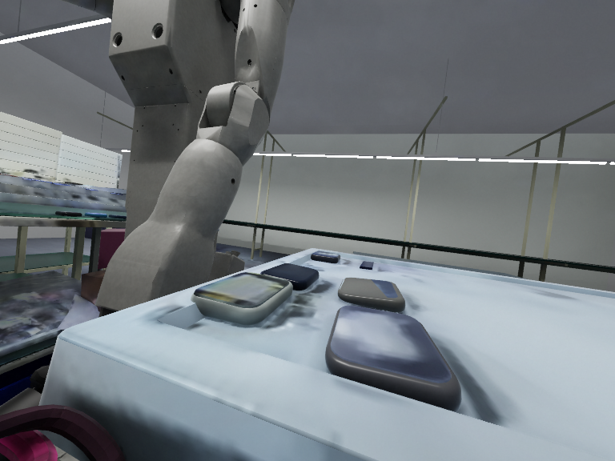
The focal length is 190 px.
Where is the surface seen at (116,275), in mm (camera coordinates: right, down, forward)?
(-242, 57, 242)

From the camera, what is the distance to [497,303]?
166 millimetres

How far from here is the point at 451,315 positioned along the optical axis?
126 mm

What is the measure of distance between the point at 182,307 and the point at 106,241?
176.4cm

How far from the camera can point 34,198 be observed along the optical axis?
56.4 centimetres

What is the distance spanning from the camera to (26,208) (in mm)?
564

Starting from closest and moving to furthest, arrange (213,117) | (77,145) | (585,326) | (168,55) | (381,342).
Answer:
(381,342) < (585,326) < (213,117) < (168,55) < (77,145)

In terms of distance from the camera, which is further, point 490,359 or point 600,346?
point 600,346

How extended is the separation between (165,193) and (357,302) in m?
0.30

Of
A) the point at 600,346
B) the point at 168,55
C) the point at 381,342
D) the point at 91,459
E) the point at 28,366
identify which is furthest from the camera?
the point at 28,366

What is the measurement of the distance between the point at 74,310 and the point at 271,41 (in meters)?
1.06

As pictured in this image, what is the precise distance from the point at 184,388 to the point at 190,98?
58.5 cm

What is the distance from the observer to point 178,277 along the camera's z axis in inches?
10.03

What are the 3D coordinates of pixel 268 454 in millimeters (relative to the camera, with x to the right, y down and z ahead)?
(-8, 46, 39)

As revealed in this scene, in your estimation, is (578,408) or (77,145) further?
(77,145)

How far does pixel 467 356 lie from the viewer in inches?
3.22

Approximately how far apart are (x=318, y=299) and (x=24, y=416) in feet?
0.36

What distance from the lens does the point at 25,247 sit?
1.05 m

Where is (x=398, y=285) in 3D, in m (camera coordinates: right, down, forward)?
(0.090, 0.055, 0.189)

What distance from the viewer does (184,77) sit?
42.7 cm

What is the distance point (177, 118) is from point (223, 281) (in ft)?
1.72

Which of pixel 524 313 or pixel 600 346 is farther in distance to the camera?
pixel 524 313

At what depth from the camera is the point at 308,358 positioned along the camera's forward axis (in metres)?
0.07
